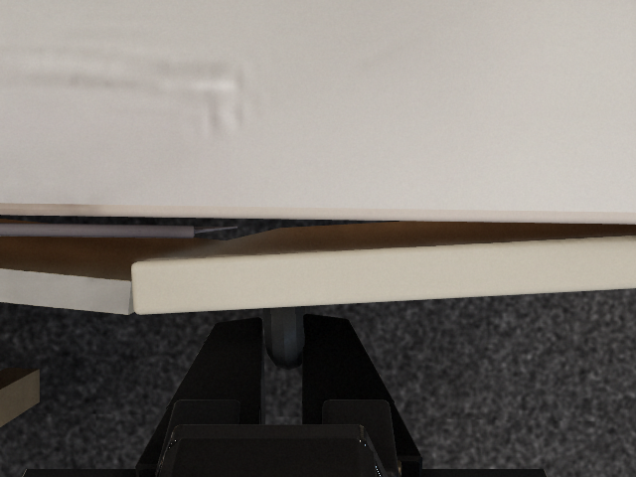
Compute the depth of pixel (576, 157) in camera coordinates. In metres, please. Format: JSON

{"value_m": 0.110}

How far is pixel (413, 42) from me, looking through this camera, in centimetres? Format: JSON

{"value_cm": 11.0}

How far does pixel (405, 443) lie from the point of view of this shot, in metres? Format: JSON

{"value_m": 0.136}

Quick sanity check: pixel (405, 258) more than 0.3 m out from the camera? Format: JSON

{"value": false}

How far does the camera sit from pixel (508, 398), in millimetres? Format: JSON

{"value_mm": 644}

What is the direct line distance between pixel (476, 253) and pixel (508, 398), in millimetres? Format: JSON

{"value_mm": 558}

